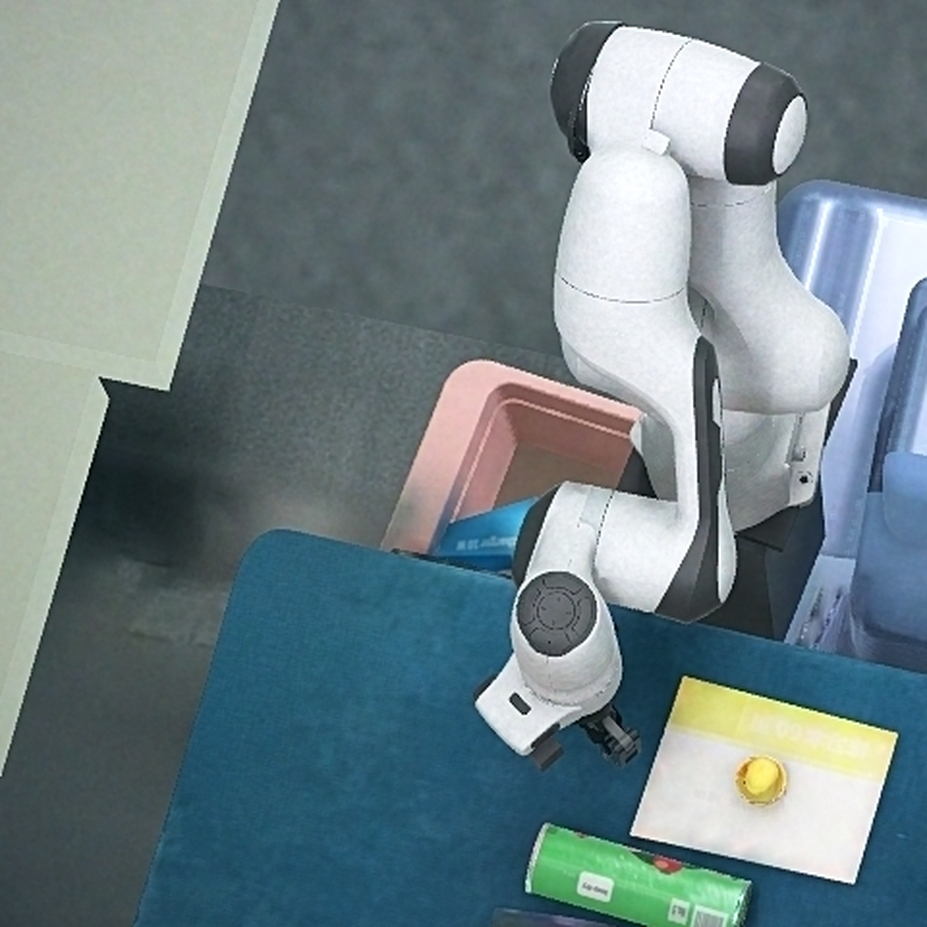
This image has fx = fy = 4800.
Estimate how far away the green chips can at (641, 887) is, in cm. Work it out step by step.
Physical size ≈ 20.0 cm
Edges: (536, 857), (745, 917)
Apparent size = √((745 − 536)² + (917 − 857)²) = 217 px
Distance = focal length × physical size / apparent size = 4800 × 20.0 / 217 = 442.4 cm
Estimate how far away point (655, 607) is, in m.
4.096
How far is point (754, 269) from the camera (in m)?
4.165
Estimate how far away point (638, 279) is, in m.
3.948
